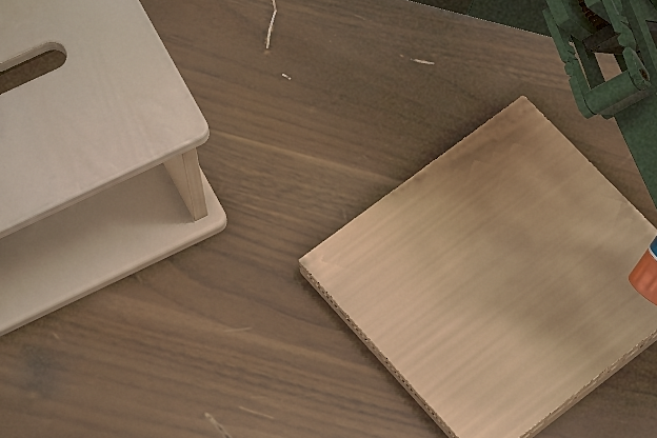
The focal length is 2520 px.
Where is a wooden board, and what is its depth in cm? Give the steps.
Location: (493, 285)
Edge pixels: (388, 370), (617, 189)
Size in the image = sqrt((617 - 388)^2 + (370 - 189)^2) = 292 px
Real size ≈ 15.4 cm
Depth = focal length * real size / size in the image = 2520 * 15.4 / 292 = 132.9 cm
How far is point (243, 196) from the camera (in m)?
1.322
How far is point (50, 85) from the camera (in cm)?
122.4
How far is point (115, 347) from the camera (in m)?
1.283
